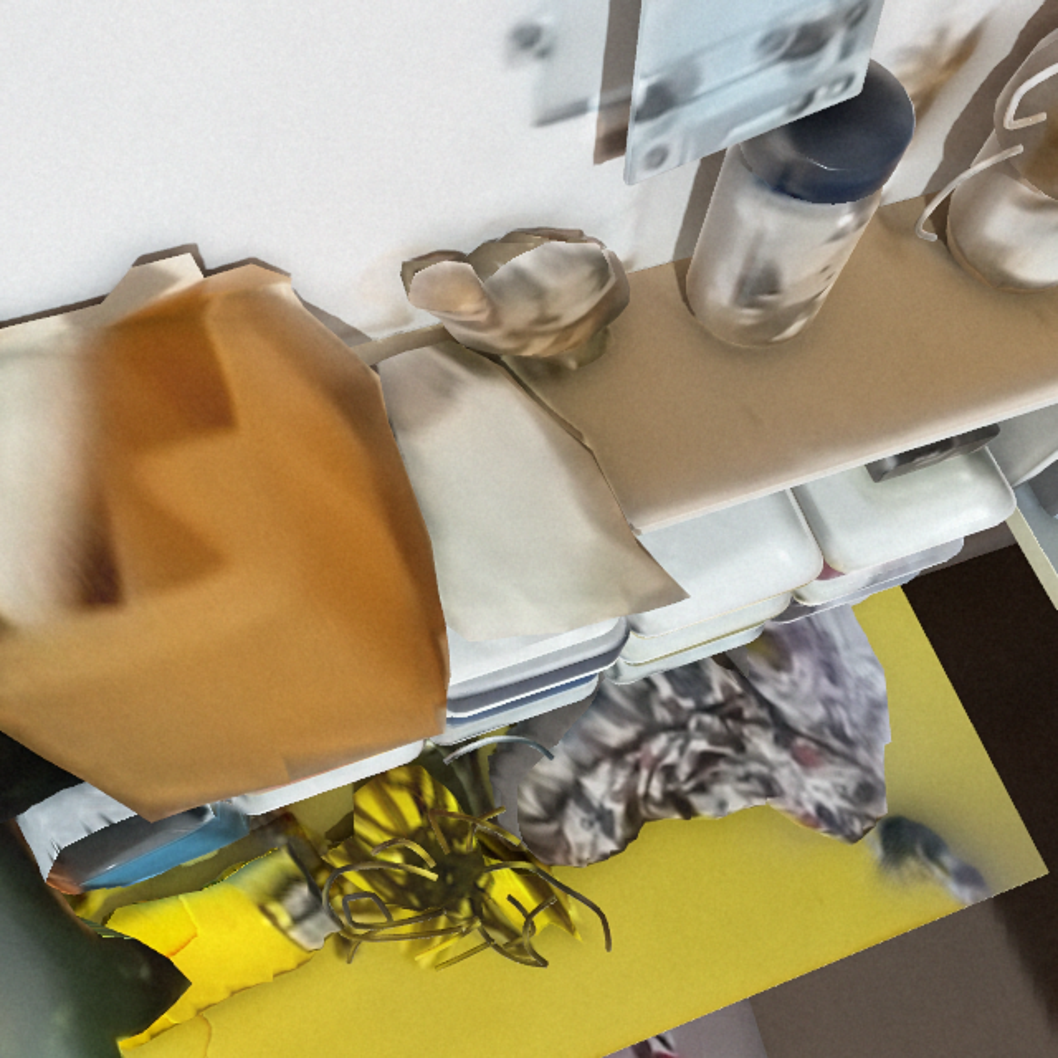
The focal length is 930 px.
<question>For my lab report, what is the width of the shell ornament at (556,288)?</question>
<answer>48mm.</answer>
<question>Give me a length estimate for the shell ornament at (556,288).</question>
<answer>93mm.</answer>
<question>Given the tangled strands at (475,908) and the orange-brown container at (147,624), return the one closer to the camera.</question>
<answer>The orange-brown container.</answer>
